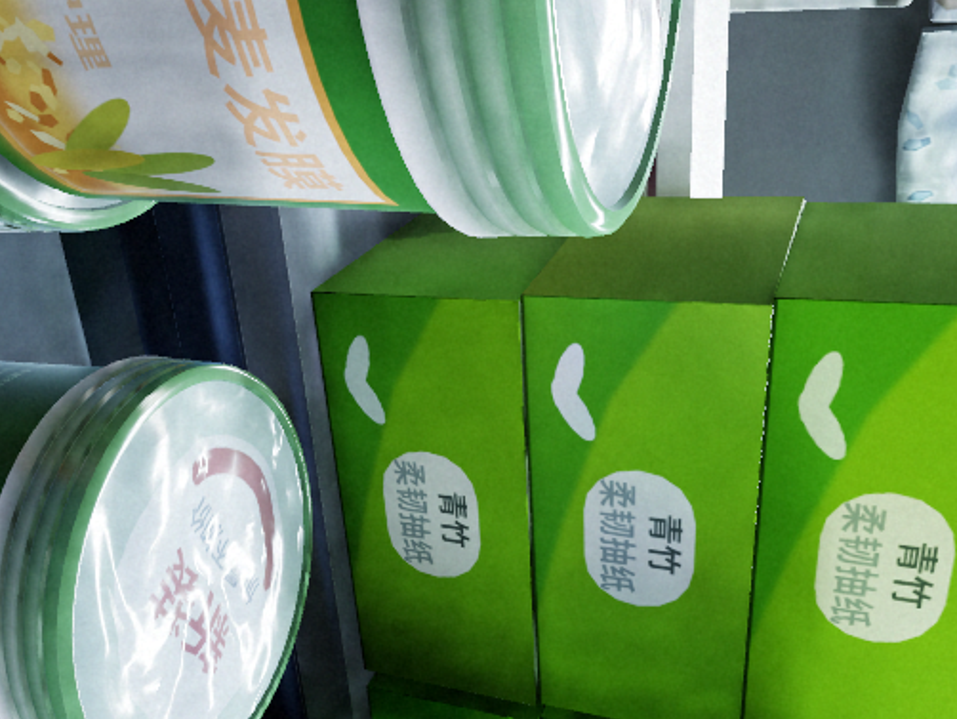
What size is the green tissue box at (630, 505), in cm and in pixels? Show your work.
Physical span: about 21.5 cm
Endpoints: (605, 716), (669, 196)
Span in pixels = sqrt((669 - 605)^2 + (716 - 196)^2) = 524 px
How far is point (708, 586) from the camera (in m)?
0.382
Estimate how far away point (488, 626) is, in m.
0.431
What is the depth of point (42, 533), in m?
0.192
